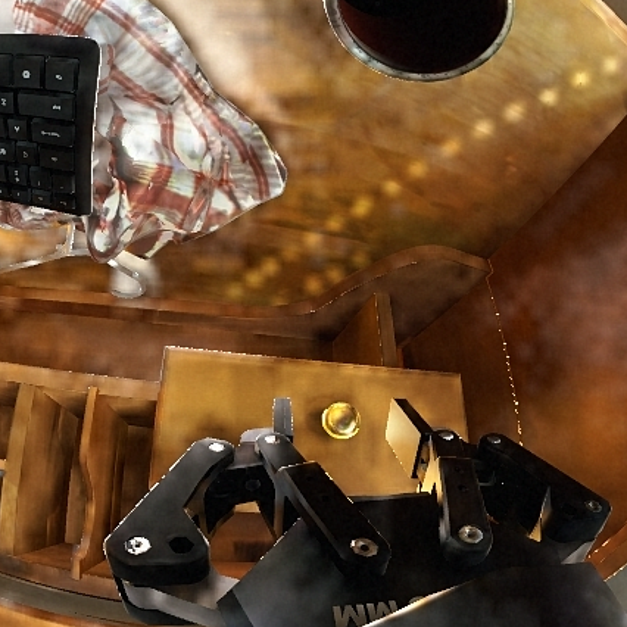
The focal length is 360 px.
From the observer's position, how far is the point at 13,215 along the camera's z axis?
0.236 metres

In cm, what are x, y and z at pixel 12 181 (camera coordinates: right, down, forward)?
(-20.6, -9.9, 18.2)

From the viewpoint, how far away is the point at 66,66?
13.2 centimetres

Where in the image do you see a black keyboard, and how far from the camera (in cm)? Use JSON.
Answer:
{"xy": [34, 128], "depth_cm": 15.6}

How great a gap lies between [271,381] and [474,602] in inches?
7.08

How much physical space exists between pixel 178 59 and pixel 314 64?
0.083 meters

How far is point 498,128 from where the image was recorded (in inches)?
9.21

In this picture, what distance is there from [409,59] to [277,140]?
5.38 inches

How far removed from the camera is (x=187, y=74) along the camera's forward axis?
0.584 ft

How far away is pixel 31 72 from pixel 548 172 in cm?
38.7

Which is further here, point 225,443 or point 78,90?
point 78,90

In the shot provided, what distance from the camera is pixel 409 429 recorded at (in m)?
0.139

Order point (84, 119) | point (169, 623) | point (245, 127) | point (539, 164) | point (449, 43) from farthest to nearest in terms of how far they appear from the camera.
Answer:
point (539, 164), point (245, 127), point (84, 119), point (449, 43), point (169, 623)

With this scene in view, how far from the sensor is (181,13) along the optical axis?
155 millimetres

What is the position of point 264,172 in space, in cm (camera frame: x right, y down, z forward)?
(-3.7, -11.1, 27.1)

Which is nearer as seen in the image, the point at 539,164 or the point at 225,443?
the point at 225,443

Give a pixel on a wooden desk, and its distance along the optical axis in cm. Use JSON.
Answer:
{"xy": [19, 621], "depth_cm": 12.0}

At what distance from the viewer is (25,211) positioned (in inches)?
9.50

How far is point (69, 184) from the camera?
194 mm
